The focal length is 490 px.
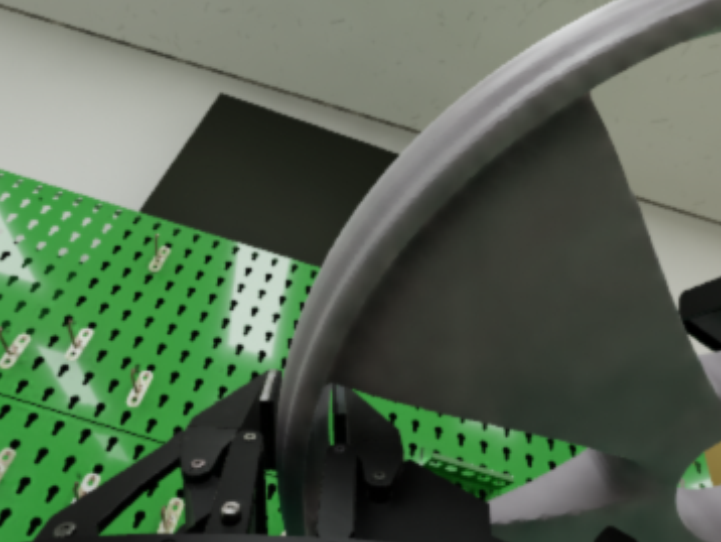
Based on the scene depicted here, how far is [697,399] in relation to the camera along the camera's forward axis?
0.143m

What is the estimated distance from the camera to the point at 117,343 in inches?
37.97

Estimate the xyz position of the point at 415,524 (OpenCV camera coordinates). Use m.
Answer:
(0.012, 0.058, 0.111)

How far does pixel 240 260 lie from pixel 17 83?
3.853ft

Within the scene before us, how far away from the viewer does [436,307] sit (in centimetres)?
12.9

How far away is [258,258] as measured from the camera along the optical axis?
117.6 centimetres

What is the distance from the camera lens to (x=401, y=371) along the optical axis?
0.136m

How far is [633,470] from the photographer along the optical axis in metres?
0.156

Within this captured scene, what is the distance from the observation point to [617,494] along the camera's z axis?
15.9 cm

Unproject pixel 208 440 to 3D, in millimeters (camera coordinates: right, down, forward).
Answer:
(-39, 43, 120)

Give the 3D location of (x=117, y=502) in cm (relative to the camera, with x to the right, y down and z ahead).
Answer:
(-5.1, 4.8, 9.8)

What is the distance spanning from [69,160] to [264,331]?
0.938 meters

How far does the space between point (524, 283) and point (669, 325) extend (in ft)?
0.134

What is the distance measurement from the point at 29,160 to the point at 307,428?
1686 millimetres

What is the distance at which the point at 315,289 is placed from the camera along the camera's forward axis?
0.444ft

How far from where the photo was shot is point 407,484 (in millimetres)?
125
